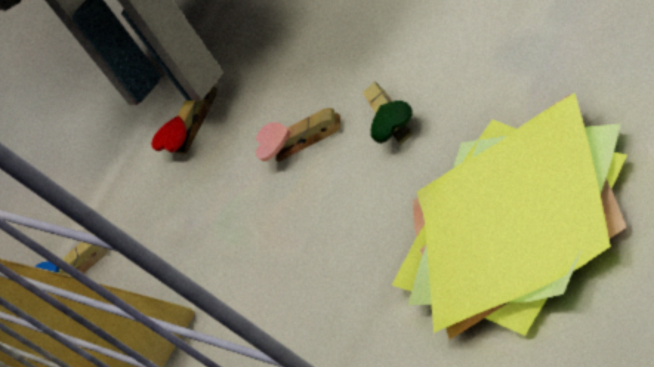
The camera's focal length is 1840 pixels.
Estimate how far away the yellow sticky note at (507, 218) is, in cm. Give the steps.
Actual span ≈ 7.5 cm
Edges: (427, 263), (594, 170)
Span in pixels = √((594 − 427)² + (263 − 170)²) = 191 px
Depth = focal length × actual span / span in pixels = 1840 × 7.5 / 191 = 72.3 cm
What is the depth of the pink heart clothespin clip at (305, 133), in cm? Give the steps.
Actual span ≈ 3.8 cm
Edges: (259, 146), (340, 124)
Span in pixels = √((340 − 259)² + (146 − 124)²) = 84 px
Depth = focal length × actual span / span in pixels = 1840 × 3.8 / 84 = 83.2 cm
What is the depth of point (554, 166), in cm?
69.4
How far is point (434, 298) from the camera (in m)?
0.687
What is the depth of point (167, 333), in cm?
40.4
